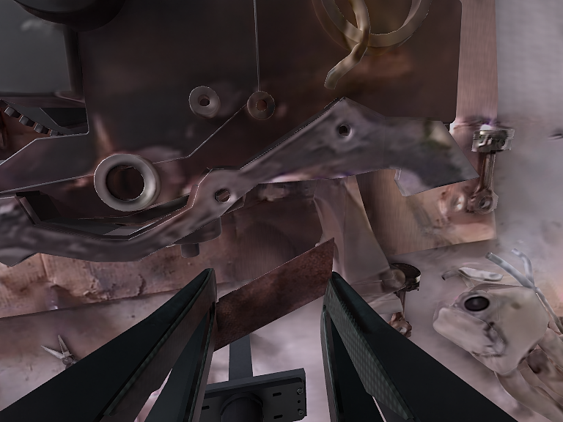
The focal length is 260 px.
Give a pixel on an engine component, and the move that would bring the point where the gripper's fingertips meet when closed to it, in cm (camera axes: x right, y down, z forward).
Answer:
(482,321), offset (39.0, 18.3, 40.0)

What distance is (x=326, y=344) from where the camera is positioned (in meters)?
0.087

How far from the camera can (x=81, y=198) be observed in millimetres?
119

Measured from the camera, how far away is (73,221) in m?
0.116

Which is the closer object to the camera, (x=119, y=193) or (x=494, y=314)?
(x=119, y=193)

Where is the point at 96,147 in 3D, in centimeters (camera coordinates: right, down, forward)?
(-8.5, -2.9, 12.0)

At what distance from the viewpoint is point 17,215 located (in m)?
0.103

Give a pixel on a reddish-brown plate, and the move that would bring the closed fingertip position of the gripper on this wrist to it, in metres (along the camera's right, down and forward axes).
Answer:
(237, 323), offset (-0.011, 0.013, -0.004)

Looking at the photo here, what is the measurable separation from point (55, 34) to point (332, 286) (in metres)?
0.147

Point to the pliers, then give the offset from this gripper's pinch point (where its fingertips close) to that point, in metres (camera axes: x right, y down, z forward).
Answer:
(70, 360), offset (-0.414, 0.268, 0.419)

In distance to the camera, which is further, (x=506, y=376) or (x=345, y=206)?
(x=506, y=376)

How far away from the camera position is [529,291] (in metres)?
0.519

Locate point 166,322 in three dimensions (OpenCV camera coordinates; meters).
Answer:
(-0.028, 0.027, 0.063)

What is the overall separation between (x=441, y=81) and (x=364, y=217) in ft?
0.613

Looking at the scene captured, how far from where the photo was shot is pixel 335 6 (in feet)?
0.392

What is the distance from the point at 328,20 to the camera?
12.2 cm

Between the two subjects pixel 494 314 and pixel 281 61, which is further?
pixel 494 314

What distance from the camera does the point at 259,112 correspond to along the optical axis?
0.414 feet

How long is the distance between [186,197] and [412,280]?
0.566 meters

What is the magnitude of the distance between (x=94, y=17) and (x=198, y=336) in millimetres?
133
